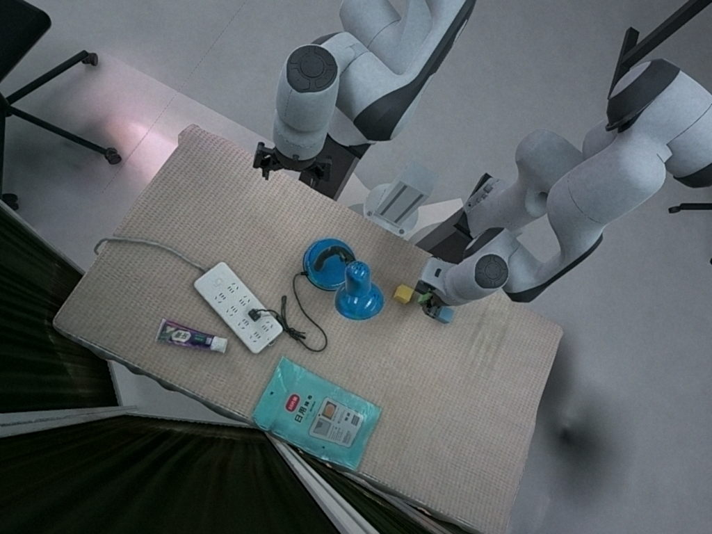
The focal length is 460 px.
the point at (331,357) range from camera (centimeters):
114.3
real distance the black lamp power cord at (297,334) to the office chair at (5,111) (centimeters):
149.1
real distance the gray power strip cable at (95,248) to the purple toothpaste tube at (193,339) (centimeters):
35.4
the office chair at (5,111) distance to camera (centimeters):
169.5
